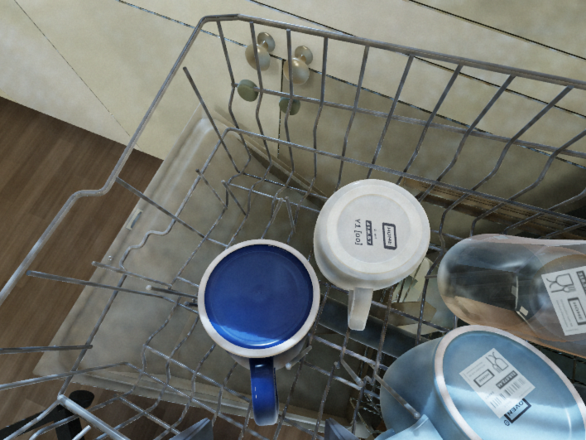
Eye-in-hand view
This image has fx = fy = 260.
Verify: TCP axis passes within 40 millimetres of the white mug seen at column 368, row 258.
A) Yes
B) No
B
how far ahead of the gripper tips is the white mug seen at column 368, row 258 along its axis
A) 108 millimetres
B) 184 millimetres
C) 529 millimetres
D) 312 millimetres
A
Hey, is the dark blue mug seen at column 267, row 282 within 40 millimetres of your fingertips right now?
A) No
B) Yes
A
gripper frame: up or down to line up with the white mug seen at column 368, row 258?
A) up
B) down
A
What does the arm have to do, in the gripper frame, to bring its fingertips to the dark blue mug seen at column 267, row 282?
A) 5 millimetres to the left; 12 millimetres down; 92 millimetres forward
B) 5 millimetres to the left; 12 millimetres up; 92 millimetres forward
B
